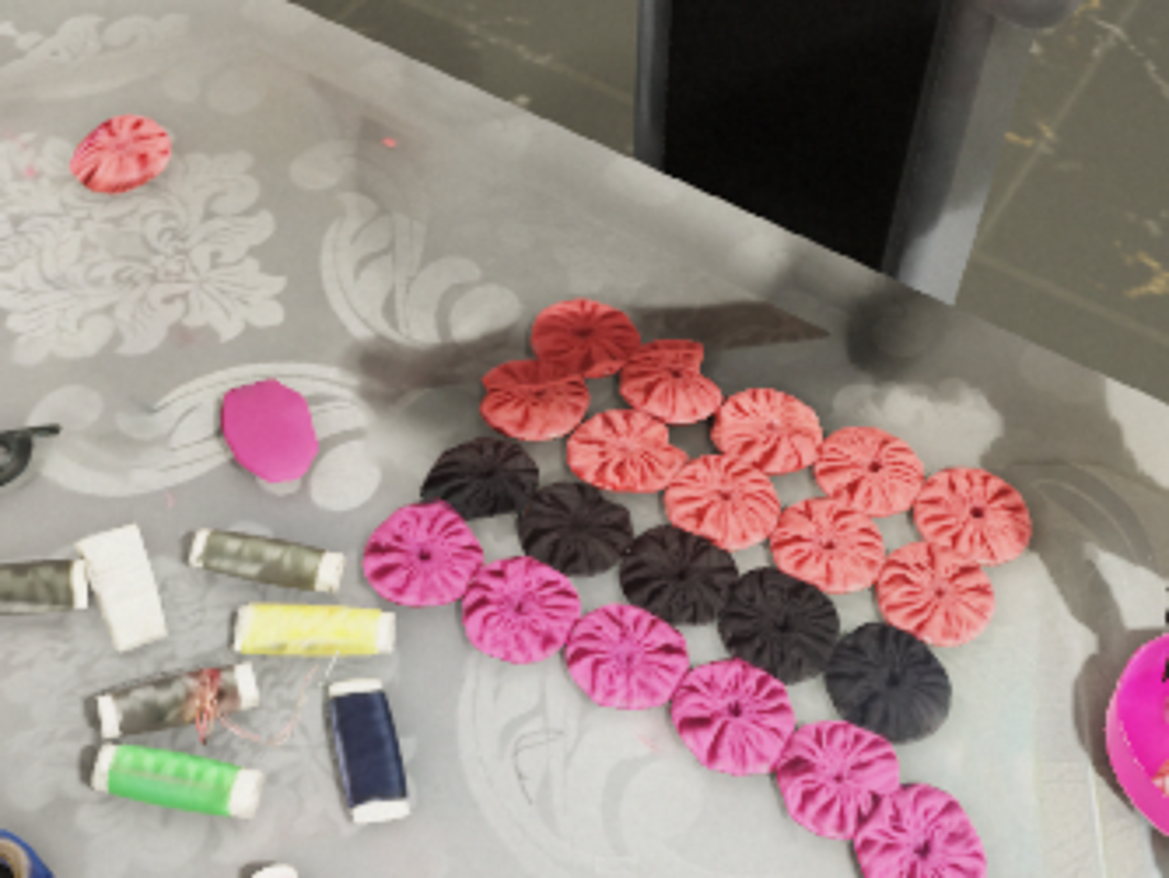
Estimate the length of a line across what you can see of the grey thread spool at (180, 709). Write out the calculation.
True size ~ 5.8 cm
Edges: (101, 723), (258, 697)
Size in pixels = sqrt((258 - 101)**2 + (723 - 697)**2) = 159 px
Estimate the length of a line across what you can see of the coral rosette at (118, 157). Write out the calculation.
True size ~ 5.1 cm
Edges: (82, 185), (160, 126)
Size in pixels = sqrt((160 - 82)**2 + (185 - 126)**2) = 98 px
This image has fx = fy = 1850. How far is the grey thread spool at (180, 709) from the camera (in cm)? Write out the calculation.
Depth = focal length * true size / size in pixels = 1850 * 5.8 / 159 = 67.5 cm
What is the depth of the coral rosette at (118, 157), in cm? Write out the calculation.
Depth = focal length * true size / size in pixels = 1850 * 5.1 / 98 = 96.3 cm
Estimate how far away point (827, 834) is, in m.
0.70
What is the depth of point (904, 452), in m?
0.82
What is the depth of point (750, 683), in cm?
73.4
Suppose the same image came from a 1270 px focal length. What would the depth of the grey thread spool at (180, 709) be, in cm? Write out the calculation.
Depth = focal length * true size / size in pixels = 1270 * 5.8 / 159 = 46.3 cm
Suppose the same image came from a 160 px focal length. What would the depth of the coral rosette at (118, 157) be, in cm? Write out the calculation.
Depth = focal length * true size / size in pixels = 160 * 5.1 / 98 = 8.3 cm
